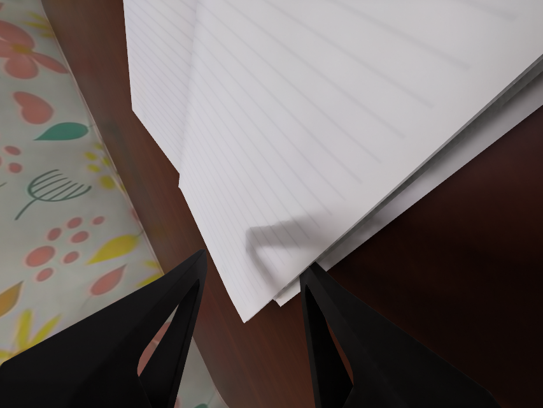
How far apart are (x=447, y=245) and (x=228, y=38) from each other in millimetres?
131

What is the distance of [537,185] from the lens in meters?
0.070

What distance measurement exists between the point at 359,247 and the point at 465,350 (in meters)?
0.056

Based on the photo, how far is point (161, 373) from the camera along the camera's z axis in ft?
0.258

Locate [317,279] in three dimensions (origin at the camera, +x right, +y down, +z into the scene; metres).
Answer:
(0.017, 0.029, 0.086)

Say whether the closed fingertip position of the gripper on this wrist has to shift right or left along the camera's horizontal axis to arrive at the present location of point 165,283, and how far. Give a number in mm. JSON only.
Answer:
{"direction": "left", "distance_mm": 27}

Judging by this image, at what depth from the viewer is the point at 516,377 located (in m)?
0.089

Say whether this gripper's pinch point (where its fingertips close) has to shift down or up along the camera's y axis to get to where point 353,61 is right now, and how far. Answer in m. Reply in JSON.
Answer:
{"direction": "up", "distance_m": 0.069}

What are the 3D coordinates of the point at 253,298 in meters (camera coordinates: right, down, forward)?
(-0.013, 0.060, 0.139)

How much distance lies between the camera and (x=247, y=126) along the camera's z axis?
105 millimetres

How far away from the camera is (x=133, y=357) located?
0.051 metres

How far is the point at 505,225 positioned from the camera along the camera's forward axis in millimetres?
77

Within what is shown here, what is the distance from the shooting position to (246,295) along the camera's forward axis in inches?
5.72

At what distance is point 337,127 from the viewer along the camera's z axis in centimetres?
6.9

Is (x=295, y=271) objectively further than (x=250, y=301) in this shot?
No

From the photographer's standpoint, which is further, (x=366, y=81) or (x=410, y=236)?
(x=410, y=236)

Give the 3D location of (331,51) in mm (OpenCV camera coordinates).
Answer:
(17, -45, 66)

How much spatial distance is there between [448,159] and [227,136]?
9.8 cm

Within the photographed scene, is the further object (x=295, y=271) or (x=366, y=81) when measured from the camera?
(x=295, y=271)

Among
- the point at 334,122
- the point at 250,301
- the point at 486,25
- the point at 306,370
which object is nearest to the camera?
the point at 486,25

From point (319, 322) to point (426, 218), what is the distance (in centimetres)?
6.1

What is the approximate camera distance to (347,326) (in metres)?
0.061

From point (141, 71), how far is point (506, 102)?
0.888ft

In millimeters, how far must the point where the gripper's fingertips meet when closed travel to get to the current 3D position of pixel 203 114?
100

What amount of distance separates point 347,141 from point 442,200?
48 millimetres

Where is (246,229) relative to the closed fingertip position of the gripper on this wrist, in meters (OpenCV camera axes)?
(-0.005, -0.015, 0.011)

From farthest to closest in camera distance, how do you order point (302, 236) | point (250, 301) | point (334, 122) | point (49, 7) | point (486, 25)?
point (49, 7) → point (250, 301) → point (302, 236) → point (334, 122) → point (486, 25)
